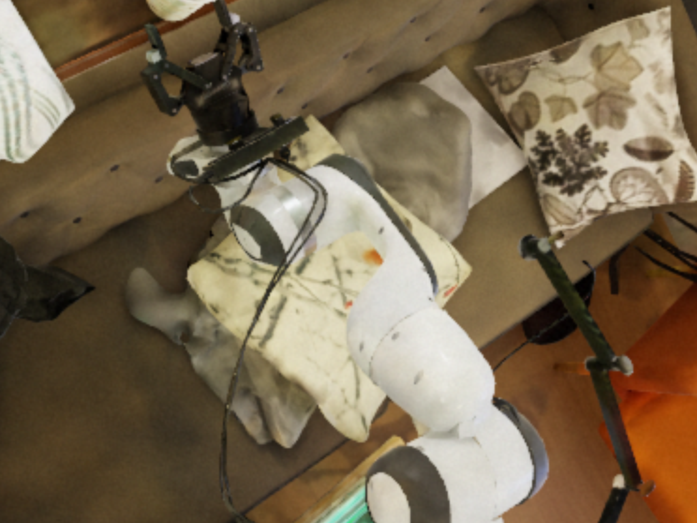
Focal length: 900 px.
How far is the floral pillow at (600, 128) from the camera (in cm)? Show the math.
Actual size: about 37.5 cm
Edge pixels: (573, 41), (626, 209)
Size in the image = sqrt((626 - 573)^2 + (209 - 41)^2) = 176 px
Depth = focal length * actual size / size in the image = 900 * 37.5 / 176 = 191.8 cm
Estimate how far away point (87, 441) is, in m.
1.598
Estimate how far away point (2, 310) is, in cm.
130.4
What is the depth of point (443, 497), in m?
0.882
